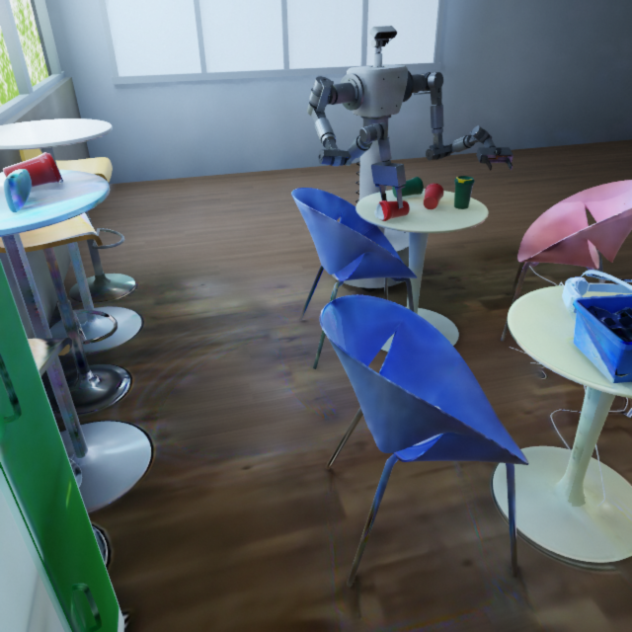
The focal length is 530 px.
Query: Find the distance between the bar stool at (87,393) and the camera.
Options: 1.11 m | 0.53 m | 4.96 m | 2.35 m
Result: 2.35 m
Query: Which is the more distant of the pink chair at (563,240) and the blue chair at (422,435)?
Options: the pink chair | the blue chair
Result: the pink chair
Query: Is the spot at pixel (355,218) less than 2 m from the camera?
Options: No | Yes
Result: No
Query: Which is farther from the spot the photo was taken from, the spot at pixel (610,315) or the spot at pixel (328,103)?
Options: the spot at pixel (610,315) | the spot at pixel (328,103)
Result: the spot at pixel (328,103)
